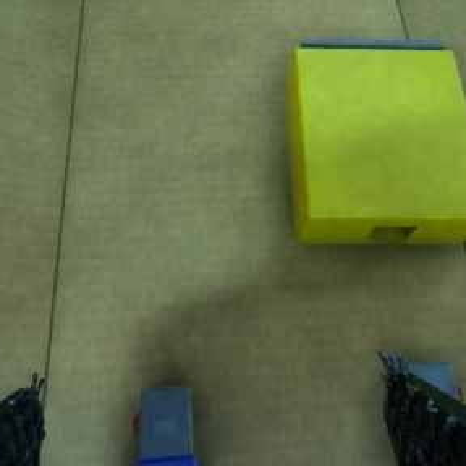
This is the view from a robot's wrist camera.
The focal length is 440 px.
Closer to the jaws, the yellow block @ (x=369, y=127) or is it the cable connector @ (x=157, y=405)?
the cable connector

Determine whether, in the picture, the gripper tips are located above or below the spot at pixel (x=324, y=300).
below

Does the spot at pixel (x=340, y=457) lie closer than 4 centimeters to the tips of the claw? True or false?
false

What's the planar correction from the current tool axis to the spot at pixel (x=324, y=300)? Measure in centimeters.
right: 3.9 centimeters / down: 1.0 centimeters

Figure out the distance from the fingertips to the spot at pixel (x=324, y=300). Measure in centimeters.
6.9 centimeters

